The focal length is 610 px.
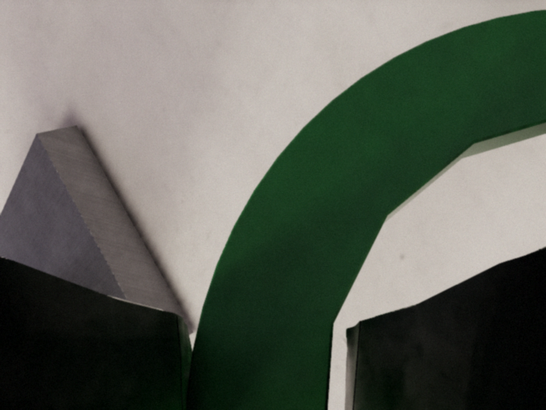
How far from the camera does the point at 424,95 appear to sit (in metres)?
0.091

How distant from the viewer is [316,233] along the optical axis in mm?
85

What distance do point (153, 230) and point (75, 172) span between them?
0.058m

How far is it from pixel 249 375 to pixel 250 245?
1.8 cm

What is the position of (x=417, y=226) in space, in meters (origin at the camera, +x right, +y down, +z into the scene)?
(0.054, 0.008, 0.224)

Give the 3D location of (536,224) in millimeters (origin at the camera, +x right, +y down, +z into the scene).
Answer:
(84, 6, 193)

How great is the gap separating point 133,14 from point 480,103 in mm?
250

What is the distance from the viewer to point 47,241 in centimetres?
38.5

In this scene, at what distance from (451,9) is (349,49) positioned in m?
0.042

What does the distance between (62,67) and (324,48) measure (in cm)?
20.2

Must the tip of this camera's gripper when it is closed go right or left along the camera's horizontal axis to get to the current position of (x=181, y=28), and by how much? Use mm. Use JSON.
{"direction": "left", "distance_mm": 41}

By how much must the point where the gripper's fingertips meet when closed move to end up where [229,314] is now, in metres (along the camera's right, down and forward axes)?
(-0.005, 0.000, -0.002)

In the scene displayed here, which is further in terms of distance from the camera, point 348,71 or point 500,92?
point 348,71

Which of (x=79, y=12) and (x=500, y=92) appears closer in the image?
(x=500, y=92)

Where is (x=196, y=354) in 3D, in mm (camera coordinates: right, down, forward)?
(-10, 20, 81)

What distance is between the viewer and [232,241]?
0.280 ft

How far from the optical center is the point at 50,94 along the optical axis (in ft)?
1.271

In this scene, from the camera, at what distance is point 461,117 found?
0.090 metres

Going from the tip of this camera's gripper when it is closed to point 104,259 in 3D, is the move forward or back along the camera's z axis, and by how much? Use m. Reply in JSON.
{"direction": "forward", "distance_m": 0.254}

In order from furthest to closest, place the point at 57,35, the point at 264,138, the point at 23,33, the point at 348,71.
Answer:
the point at 23,33 → the point at 57,35 → the point at 264,138 → the point at 348,71

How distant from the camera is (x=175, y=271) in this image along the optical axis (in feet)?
1.134

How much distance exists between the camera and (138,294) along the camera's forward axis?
33.9cm

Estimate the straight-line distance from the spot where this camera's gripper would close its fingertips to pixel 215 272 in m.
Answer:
0.009

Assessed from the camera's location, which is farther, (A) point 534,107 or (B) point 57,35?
(B) point 57,35

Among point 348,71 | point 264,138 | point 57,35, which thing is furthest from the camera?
point 57,35

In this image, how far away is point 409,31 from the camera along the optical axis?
0.204 m

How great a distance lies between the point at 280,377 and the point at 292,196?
0.025 metres
